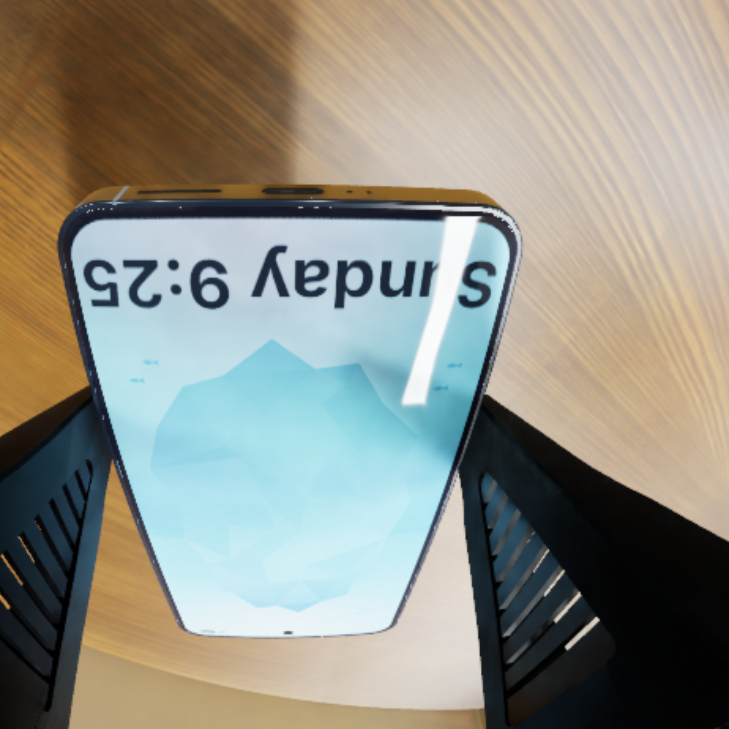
Q: At what distance from the camera does the phone at (335, 330) appear in inches? Leave out the unit.
A: 3.0
Q: i need the depth for point (452, 109)
Measure in inches. Leave out the unit.
A: 5.7
Q: How far does the camera sit from point (324, 186) in inches? Leave out the unit.
A: 2.7
Q: Depth-wise, which is further back, point (351, 513) or point (447, 576)?
A: point (447, 576)
Q: is point (3, 441) further away than 5 in from cam
A: no
